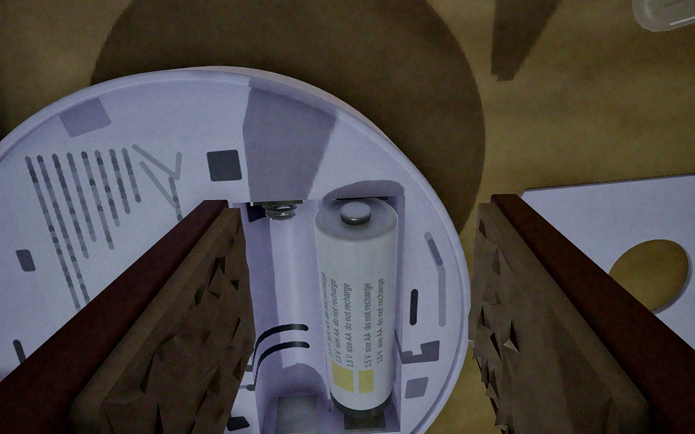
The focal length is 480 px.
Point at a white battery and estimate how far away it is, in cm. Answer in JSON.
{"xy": [358, 333], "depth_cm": 8.6}
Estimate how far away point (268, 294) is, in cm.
10.3
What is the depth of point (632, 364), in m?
0.032
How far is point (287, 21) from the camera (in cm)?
10.7
